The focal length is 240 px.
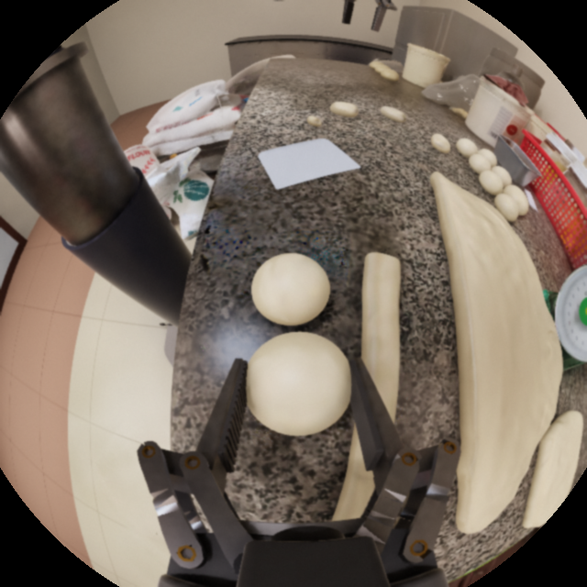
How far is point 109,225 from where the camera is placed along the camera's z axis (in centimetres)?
24.8

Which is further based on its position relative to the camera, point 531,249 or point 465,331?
point 531,249

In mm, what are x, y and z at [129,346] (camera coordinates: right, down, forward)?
(-809, 261, 947)

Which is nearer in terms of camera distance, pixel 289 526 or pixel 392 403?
pixel 289 526

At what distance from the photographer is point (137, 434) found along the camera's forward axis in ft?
2.568

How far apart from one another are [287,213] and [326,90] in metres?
0.478

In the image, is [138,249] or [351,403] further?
[138,249]

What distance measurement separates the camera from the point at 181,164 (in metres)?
0.884

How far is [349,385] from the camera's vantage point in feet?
0.403

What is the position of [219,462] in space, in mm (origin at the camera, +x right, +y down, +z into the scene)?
(-30, 69, 75)

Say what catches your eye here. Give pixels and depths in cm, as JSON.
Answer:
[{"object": "red plastic basket", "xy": [531, 185], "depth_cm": 34.0}, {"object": "large dough sheet", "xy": [503, 427], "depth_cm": 13.9}, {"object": "dough ball", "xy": [280, 371], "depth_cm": 11.8}]

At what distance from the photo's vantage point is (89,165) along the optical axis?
173 mm

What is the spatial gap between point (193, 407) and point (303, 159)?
333 mm

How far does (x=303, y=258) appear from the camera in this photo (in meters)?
0.193

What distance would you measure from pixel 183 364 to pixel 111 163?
0.269 metres

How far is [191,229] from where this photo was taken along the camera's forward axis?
1.146 metres

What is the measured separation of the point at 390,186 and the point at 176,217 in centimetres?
131.9

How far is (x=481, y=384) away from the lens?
6.29 inches
